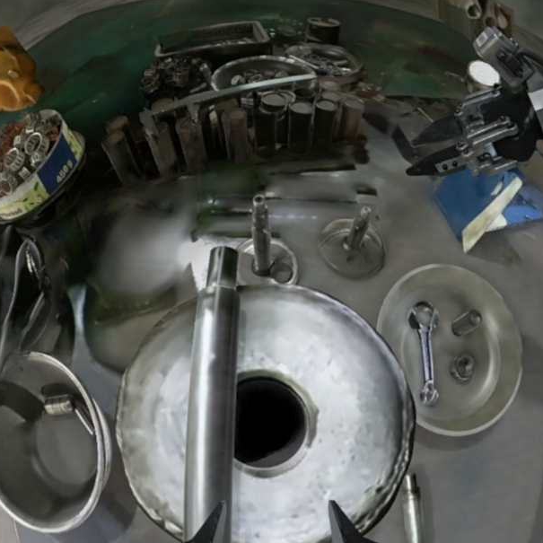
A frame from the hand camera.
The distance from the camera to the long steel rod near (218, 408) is 13.5 centimetres.
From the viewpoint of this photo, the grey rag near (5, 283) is 32.1 centimetres away.
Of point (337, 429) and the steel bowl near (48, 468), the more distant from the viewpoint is the steel bowl near (48, 468).
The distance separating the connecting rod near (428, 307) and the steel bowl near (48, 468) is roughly 57.0 centimetres.
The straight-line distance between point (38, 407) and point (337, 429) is 41.8 centimetres.
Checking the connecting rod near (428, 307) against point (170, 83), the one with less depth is the connecting rod near (428, 307).
